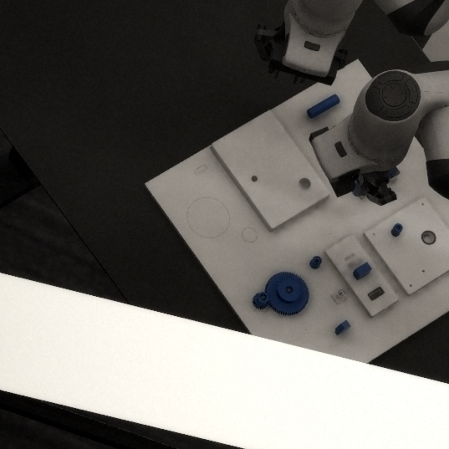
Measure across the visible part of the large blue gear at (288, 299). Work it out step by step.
True size ≈ 6.5 cm
Edge pixels: (280, 272), (294, 315)
Size in the image = sqrt((294 - 280)^2 + (315 - 272)^2) = 45 px
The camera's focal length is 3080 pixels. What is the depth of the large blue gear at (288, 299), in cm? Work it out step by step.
Distance from the camera = focal length * true size / size in the image = 3080 * 6.5 / 45 = 444.9 cm
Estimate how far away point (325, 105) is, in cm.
442.0
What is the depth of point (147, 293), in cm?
426.8
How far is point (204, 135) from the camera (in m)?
4.376
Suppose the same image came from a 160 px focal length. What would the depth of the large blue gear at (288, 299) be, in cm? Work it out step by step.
Distance from the camera = focal length * true size / size in the image = 160 * 6.5 / 45 = 23.1 cm
